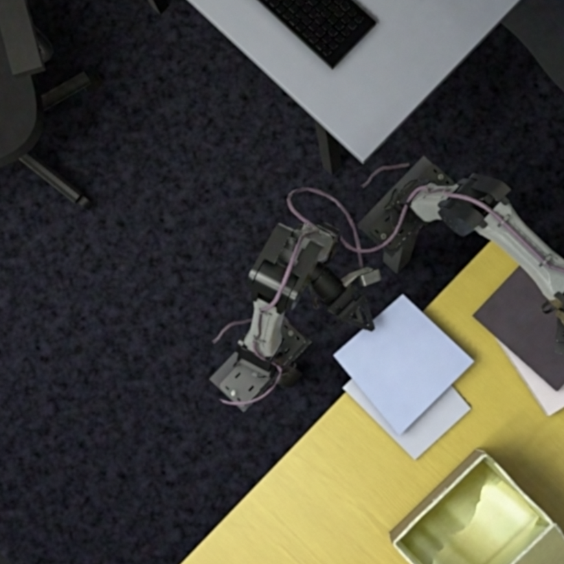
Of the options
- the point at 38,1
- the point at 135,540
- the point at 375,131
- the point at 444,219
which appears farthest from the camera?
the point at 38,1

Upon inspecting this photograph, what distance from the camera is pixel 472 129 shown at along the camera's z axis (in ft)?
9.050

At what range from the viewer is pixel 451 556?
1.876m

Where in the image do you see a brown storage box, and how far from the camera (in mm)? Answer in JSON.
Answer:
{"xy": [472, 533], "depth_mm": 1879}

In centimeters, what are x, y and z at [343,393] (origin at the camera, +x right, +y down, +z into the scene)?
(18.0, 32.7, 268.3)

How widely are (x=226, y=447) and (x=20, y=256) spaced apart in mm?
851

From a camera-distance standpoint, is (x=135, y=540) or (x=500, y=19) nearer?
(x=500, y=19)

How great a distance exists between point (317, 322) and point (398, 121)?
855 millimetres

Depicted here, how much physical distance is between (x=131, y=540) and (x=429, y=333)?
125.7 cm

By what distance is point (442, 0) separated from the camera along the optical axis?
205.1 cm

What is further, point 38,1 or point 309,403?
point 38,1

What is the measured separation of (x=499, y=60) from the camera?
278.1 centimetres

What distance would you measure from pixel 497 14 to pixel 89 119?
135.0cm

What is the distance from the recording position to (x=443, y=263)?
271.0cm

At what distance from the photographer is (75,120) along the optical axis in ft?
9.431

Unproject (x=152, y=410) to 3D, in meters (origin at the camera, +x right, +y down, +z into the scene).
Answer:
(-0.385, 0.382, 2.728)

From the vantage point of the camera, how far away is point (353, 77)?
6.710 ft

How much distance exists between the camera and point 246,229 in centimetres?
277.9
